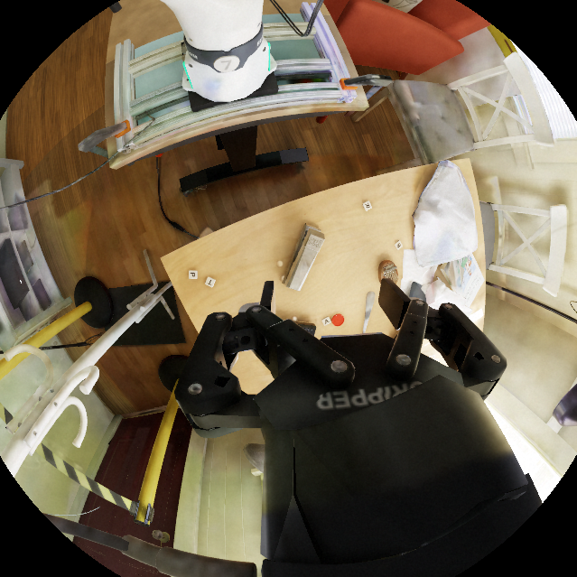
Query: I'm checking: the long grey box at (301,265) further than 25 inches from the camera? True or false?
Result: false
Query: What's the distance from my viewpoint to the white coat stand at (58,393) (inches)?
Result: roughly 9.3 inches
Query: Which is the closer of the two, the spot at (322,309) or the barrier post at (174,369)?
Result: the spot at (322,309)
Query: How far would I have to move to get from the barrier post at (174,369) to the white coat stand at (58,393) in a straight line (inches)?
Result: roughly 44.9 inches
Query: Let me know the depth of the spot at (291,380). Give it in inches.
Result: roughly 3.1 inches
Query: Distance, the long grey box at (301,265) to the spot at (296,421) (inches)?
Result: roughly 15.4 inches
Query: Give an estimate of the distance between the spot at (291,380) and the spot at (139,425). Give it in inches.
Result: roughly 76.0 inches
